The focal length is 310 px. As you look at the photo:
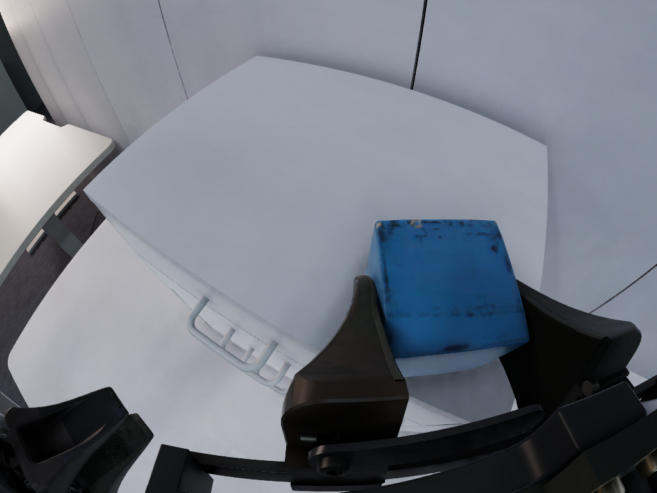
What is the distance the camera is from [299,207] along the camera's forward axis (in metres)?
0.192

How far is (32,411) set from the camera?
9.3cm

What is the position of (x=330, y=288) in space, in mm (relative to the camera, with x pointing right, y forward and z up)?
(1, 162, -22)

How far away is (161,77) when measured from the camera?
471 millimetres

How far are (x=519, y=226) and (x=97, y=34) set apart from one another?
2.756 feet

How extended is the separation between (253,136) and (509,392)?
24.9 cm

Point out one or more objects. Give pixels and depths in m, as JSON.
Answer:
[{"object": "blue block", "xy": [475, 314], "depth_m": 0.089}]

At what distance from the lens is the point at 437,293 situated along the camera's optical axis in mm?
94

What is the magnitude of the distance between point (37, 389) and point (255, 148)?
702mm

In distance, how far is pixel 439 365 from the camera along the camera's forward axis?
0.339ft

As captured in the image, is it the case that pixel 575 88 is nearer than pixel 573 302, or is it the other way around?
pixel 575 88

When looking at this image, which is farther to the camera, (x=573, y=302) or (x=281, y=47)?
(x=573, y=302)

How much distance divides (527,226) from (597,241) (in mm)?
237

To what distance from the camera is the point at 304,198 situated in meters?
0.196

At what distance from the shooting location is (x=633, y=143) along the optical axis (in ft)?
0.615

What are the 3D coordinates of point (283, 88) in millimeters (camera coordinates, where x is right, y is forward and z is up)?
(-44, 277, 157)

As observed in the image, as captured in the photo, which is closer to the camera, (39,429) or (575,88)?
(39,429)

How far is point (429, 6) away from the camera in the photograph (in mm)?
217
